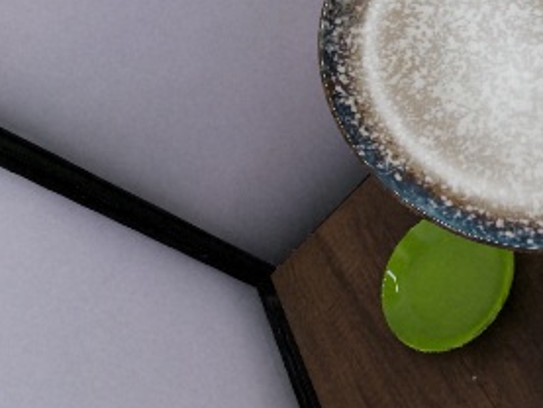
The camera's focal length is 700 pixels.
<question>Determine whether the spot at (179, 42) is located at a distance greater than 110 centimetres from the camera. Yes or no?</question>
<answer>no</answer>
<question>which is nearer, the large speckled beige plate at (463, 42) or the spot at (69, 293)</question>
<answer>the large speckled beige plate at (463, 42)</answer>
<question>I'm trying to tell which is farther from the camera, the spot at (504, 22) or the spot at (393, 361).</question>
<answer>the spot at (393, 361)</answer>
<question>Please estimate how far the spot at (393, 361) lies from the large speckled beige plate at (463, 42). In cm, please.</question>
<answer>~37.4 centimetres</answer>
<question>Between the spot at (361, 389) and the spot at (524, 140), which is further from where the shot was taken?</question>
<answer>the spot at (361, 389)</answer>
